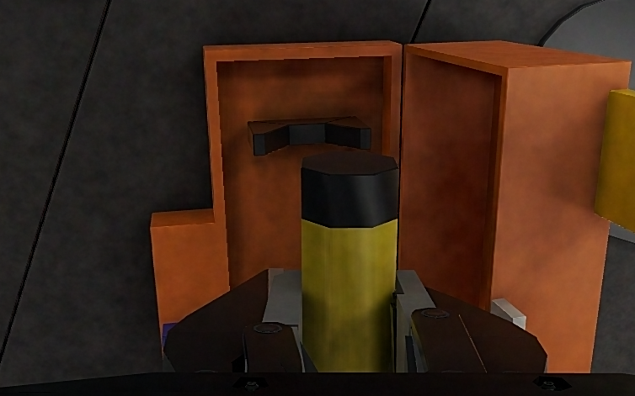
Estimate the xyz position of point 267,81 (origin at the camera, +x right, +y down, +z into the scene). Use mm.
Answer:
(-14, -33, 187)

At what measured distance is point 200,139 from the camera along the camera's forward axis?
19.4cm

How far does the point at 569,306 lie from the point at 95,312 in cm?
13.7

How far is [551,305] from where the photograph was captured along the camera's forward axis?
0.15 metres

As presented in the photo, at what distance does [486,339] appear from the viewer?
10.7 centimetres

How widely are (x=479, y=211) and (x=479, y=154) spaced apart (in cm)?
1.8

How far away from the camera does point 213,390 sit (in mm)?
53

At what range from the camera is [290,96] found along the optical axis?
0.19m

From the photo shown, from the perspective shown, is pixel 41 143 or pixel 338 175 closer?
pixel 338 175

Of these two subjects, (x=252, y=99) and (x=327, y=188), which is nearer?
(x=327, y=188)

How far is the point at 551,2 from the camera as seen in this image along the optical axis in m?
0.20

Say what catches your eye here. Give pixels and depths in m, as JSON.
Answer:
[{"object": "probe", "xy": [364, 190], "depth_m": 0.117}]

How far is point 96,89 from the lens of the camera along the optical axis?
0.18 metres

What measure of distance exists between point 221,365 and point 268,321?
1.5cm

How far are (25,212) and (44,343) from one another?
0.140 ft

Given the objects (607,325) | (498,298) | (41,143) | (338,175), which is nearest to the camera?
(338,175)

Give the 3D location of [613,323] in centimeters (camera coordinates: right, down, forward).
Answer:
(10.8, 4.6, 24.3)

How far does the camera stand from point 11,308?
0.20 meters
